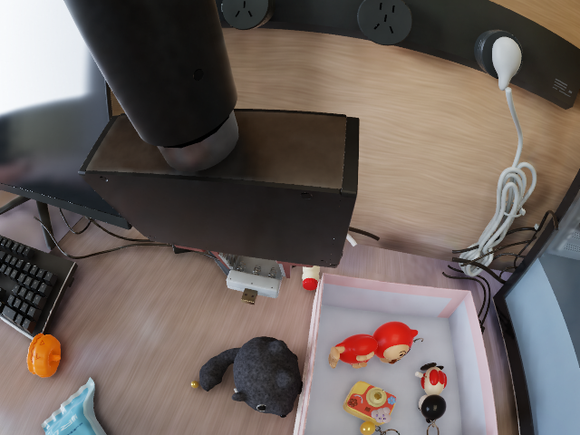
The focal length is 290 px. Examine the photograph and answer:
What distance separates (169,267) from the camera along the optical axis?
0.386 meters

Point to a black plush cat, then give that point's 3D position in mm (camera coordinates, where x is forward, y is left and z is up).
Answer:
(256,380), at (225, 30, -143)

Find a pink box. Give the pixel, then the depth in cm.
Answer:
[310, 351], 26.0 cm

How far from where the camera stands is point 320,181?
0.351 feet

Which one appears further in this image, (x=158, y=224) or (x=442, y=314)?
(x=442, y=314)

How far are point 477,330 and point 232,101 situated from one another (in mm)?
336

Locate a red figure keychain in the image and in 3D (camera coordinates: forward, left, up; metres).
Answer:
(357,354), at (0.268, -0.070, -0.141)

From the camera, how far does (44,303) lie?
10.89 inches

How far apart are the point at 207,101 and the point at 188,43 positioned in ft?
0.072

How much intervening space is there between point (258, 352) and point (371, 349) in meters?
0.115

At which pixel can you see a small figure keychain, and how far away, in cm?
[435, 384], 24.8 cm

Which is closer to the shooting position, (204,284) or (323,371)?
(323,371)

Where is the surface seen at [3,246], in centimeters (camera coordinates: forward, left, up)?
(31.5, 49.0, -4.9)

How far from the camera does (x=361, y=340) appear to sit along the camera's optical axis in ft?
0.900

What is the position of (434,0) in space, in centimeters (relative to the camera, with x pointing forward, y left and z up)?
(20.8, -14.7, 22.1)

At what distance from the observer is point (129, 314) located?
1.047 feet

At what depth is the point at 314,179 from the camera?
0.108 m

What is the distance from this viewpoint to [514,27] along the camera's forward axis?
19.4cm

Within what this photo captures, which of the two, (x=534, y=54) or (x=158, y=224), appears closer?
(x=158, y=224)

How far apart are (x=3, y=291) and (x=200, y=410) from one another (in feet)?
1.156

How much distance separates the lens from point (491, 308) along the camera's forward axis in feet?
1.169
